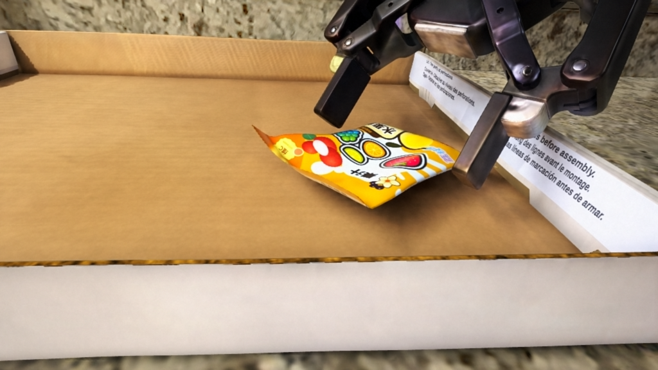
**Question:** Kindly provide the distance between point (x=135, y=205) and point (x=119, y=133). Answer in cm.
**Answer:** 9.8 centimetres

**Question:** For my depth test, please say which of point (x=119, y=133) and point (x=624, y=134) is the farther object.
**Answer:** Point (x=624, y=134)

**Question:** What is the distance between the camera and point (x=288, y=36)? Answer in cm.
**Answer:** 45.4 centimetres

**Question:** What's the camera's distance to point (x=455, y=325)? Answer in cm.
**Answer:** 10.1 centimetres

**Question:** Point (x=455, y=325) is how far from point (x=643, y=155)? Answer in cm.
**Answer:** 25.1 centimetres

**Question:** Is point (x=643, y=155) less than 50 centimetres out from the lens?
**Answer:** Yes

